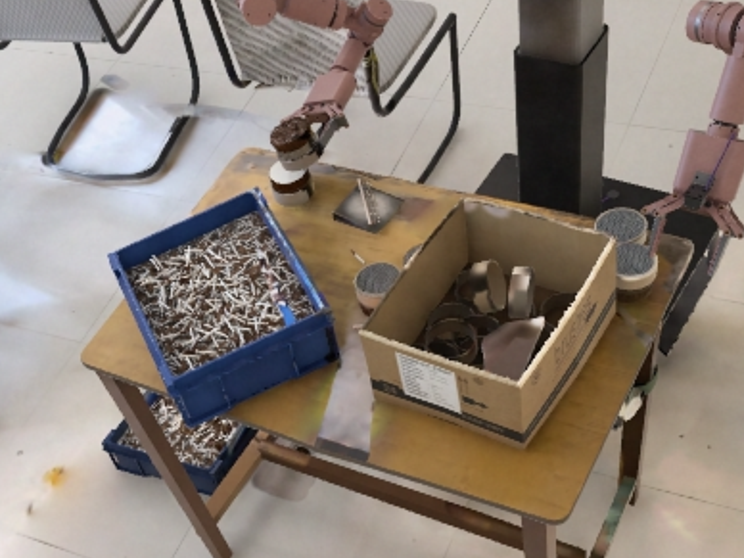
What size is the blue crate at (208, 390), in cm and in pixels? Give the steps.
Real size ≈ 29.9 cm
Opposite edges: (145, 343), (306, 269)
Apparent size = sqrt((306 - 145)^2 + (343 - 269)^2) = 177 px
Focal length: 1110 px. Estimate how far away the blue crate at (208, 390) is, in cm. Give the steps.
Distance from the camera = focal length * real size / apparent size = 1110 * 29.9 / 177 = 187.5 cm
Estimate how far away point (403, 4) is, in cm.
310.6
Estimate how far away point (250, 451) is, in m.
2.646
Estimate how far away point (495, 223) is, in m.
1.840
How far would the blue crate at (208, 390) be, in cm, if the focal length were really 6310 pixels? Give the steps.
Distance from the camera = focal length * real size / apparent size = 6310 * 29.9 / 177 = 1065.9 cm
